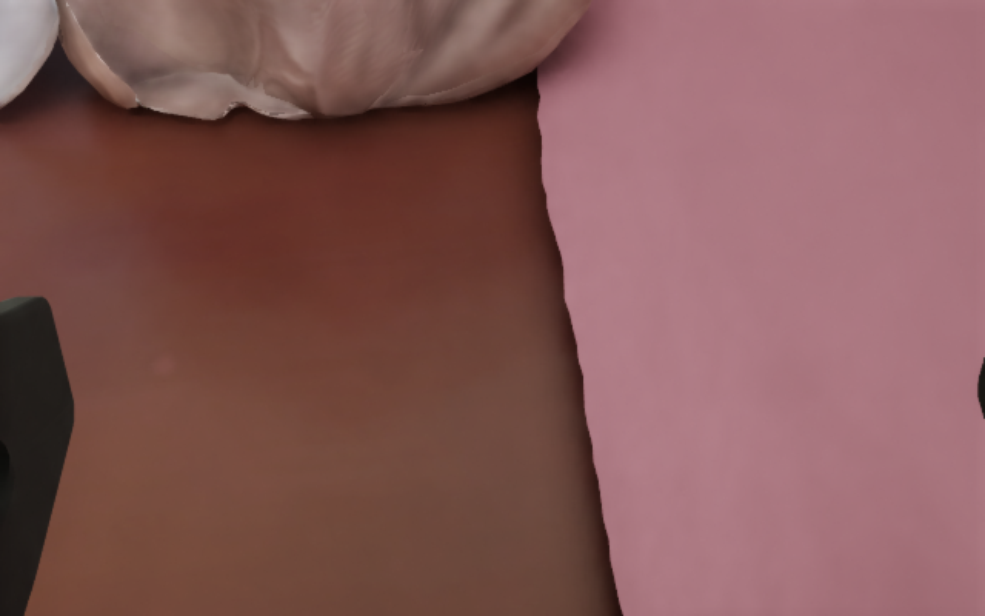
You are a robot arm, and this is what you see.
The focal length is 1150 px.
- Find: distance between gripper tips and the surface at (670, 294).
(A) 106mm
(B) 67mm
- A
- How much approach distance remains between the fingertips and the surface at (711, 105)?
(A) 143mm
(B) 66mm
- A
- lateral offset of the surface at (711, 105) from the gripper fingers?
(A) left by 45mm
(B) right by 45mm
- B
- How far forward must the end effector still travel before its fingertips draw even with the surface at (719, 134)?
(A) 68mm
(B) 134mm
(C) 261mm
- B
